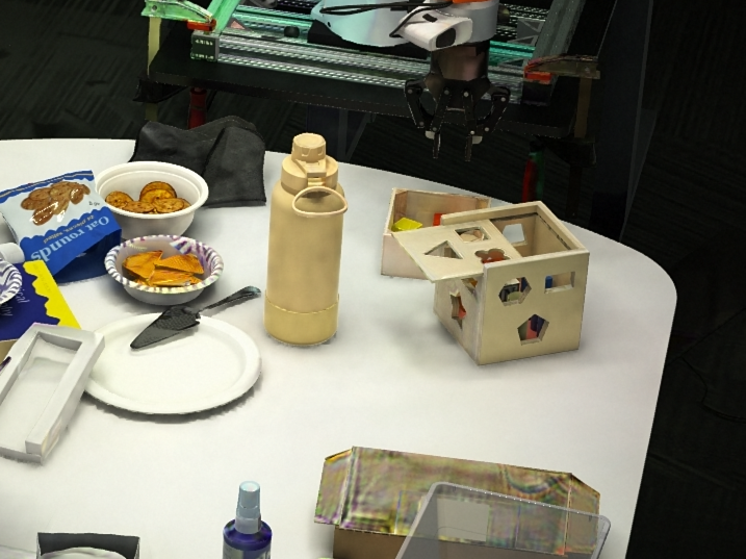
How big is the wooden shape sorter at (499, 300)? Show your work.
Actual span ≈ 19.6 cm
Edges: (484, 209), (510, 360)
Apparent span = √((510 - 484)² + (360 - 209)²) = 153 px
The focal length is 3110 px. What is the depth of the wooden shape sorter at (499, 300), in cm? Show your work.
Distance = focal length · actual span / apparent span = 3110 · 19.6 / 153 = 398.4 cm
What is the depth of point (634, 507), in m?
3.600
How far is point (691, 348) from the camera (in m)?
5.353
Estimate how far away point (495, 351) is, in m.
3.856
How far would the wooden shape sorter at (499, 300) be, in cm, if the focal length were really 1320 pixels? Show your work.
Distance = focal length · actual span / apparent span = 1320 · 19.6 / 153 = 169.1 cm
